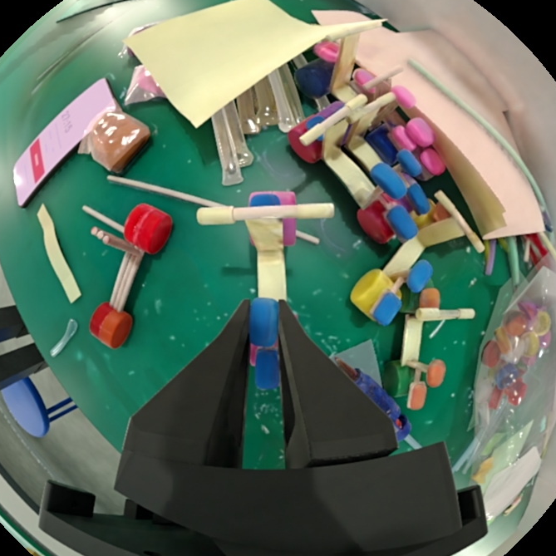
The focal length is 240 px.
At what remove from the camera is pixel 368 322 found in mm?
196

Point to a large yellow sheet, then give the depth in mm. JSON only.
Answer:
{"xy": [204, 71], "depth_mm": 159}

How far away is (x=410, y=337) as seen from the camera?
6.96 inches

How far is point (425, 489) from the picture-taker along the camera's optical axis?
28 mm

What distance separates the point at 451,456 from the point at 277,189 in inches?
15.89

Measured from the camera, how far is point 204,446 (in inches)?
1.43

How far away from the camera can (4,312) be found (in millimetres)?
261

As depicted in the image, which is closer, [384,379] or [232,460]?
[232,460]

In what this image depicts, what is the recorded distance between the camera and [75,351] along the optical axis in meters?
0.179

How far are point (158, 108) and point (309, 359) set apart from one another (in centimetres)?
24.7

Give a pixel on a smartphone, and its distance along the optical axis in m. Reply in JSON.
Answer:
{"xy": [65, 141], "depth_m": 0.158}

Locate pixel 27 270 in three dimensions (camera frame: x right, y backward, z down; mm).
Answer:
(-278, -170, -13)

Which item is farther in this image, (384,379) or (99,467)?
(99,467)

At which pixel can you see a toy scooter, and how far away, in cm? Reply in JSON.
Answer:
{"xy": [273, 224], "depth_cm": 9.8}

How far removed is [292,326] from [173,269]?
0.136 m

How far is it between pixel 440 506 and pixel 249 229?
11.3 cm

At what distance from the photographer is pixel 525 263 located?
0.210m

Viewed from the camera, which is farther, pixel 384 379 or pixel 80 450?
pixel 80 450

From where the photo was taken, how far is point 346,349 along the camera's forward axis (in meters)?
0.196

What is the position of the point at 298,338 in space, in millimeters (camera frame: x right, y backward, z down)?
(7, -75, 19)
